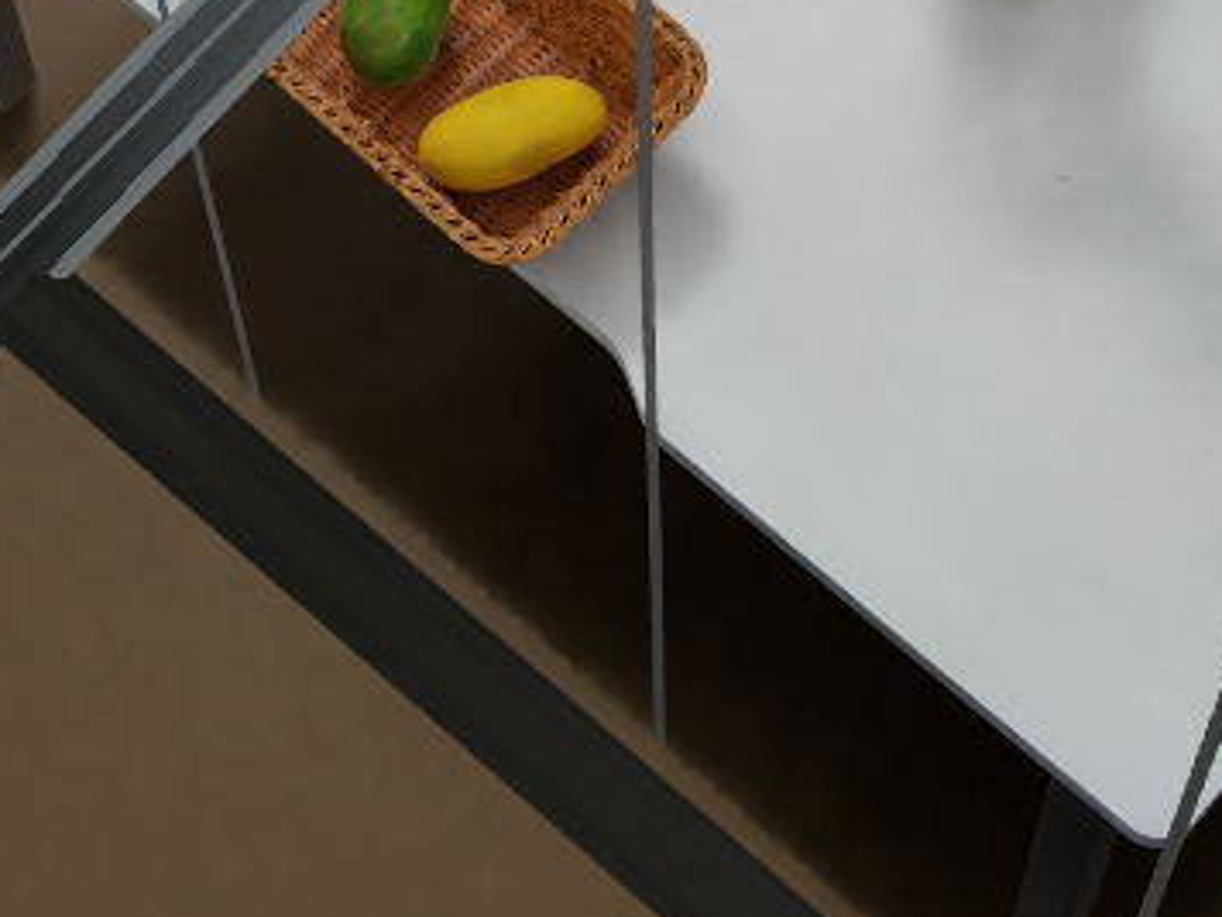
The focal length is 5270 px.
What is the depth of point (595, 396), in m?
4.004
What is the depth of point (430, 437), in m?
4.000
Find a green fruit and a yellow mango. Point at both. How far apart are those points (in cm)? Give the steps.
Green fruit: pixel (389, 12), depth ≈ 324.2 cm
Yellow mango: pixel (471, 145), depth ≈ 321.5 cm
Difference in the image plane ≈ 9.5 cm
Depth difference = 324.2 - 321.5 = 2.7 cm
Straight-line distance = sqrt(difference in the image plane^2 + depth difference^2) = sqrt(9.5^2 + 2.7^2) = 9.9 cm
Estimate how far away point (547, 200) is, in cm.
325.2
